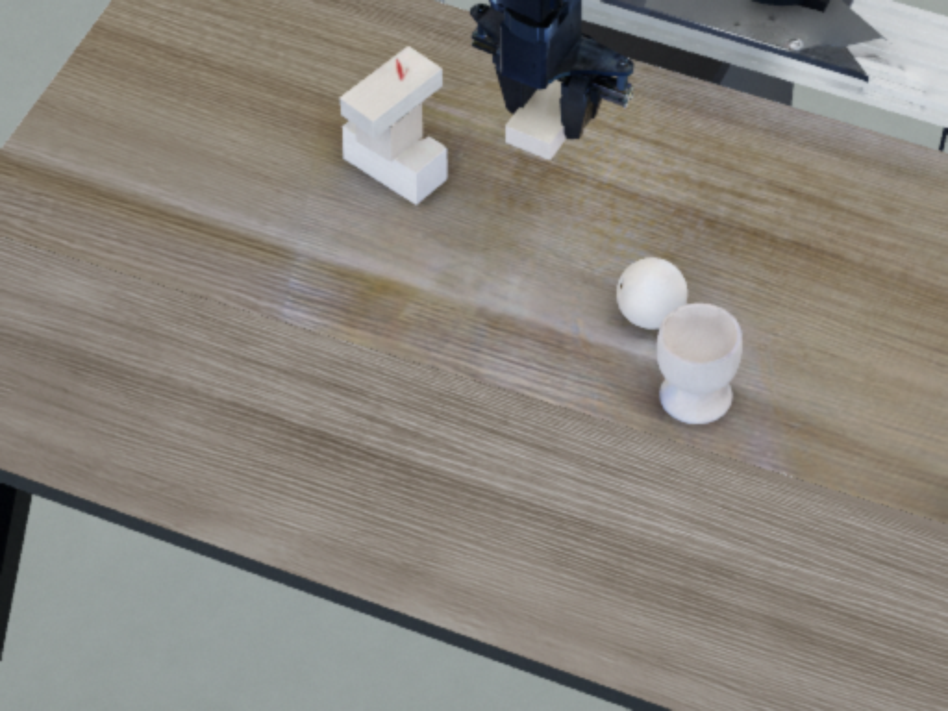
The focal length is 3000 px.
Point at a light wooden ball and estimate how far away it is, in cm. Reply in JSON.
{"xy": [641, 280], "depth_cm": 176.4}
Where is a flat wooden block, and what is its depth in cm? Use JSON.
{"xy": [400, 74], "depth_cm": 182.0}
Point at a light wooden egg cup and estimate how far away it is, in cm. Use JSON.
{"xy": [697, 363], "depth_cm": 169.9}
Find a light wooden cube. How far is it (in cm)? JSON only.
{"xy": [410, 126], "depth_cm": 183.3}
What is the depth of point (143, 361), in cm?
160.4
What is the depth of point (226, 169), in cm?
187.9
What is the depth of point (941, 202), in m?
1.855
